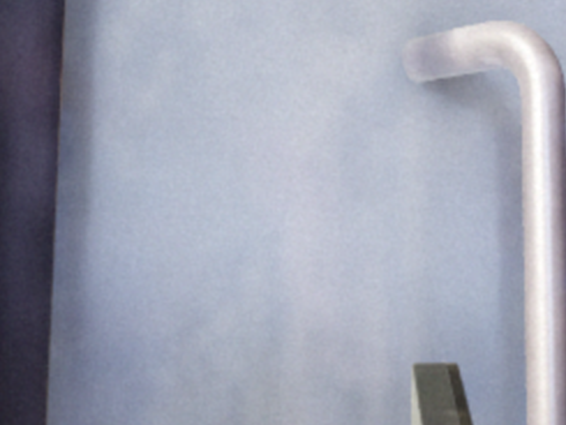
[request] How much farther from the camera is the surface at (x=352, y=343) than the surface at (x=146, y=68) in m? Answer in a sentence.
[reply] In this image, the surface at (x=352, y=343) is behind the surface at (x=146, y=68) by roughly 0.028 metres.
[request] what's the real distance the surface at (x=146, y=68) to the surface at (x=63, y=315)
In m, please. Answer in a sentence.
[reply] A string stretched from the surface at (x=146, y=68) to the surface at (x=63, y=315) would measure 0.039 metres.
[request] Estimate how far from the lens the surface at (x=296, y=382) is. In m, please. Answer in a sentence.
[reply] By my estimate, the surface at (x=296, y=382) is 0.197 metres from the camera.
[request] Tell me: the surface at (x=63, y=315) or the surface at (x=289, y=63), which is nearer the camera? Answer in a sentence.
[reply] Of the surface at (x=289, y=63) and the surface at (x=63, y=315), the one nearer the lens is the surface at (x=63, y=315).
